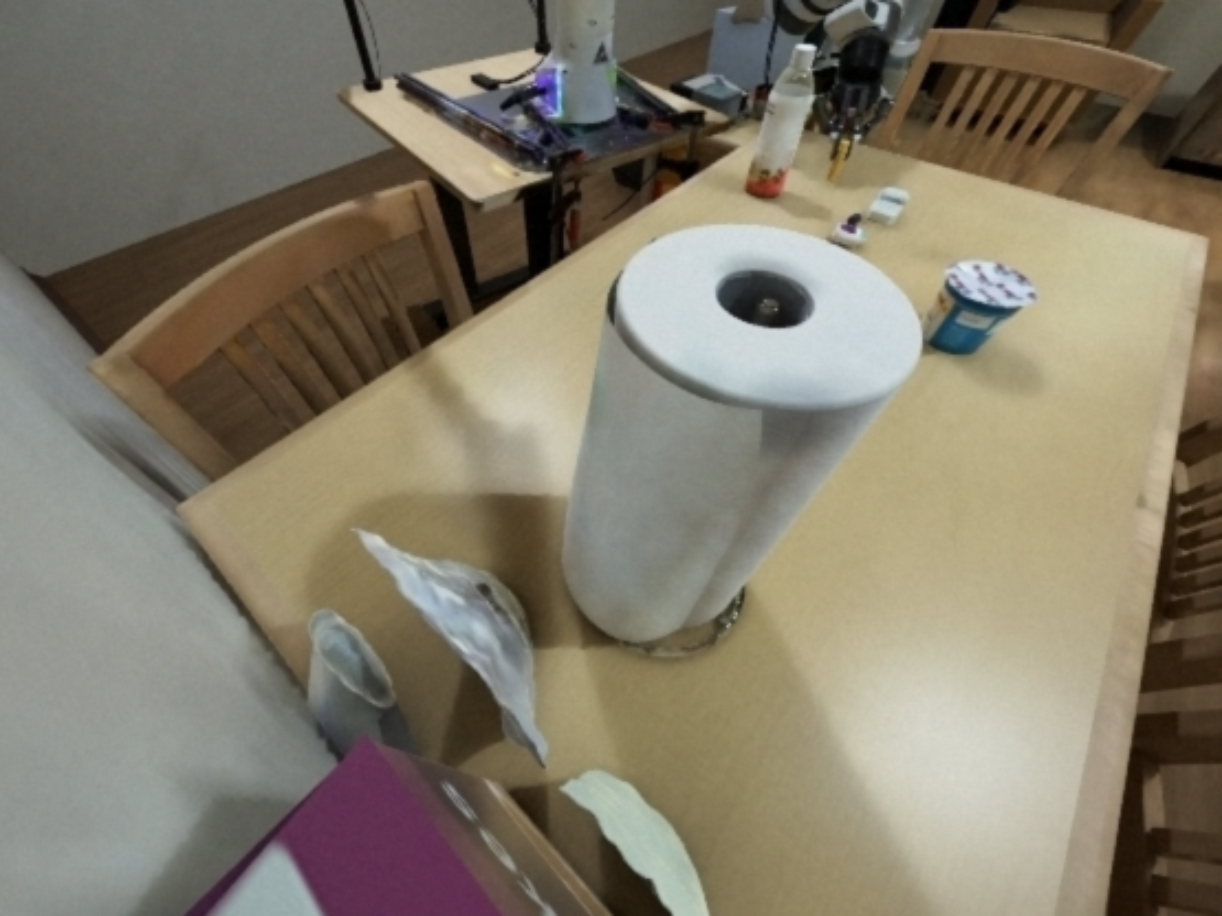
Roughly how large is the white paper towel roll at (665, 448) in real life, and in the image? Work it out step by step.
Real size: about 28.2 cm
Edges: (565, 576), (829, 242)
Size in the image = sqrt((829 - 565)^2 + (576 - 242)^2) = 426 px
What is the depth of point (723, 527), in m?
0.251
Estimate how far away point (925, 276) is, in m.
0.716
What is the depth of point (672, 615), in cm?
35.5
